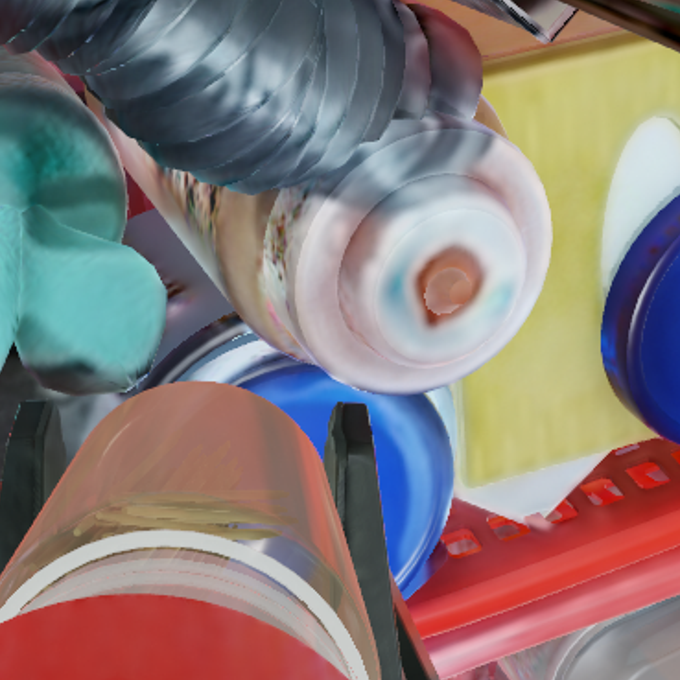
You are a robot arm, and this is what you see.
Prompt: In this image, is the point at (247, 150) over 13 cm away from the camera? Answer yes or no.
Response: Yes.

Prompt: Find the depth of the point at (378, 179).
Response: About 24.3 cm.

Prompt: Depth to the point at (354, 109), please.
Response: About 24.0 cm.

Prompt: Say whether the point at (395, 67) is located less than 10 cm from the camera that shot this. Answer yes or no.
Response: No.

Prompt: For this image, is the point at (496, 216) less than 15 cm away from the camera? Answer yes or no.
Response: No.

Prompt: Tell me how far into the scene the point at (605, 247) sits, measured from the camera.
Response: About 35.4 cm.

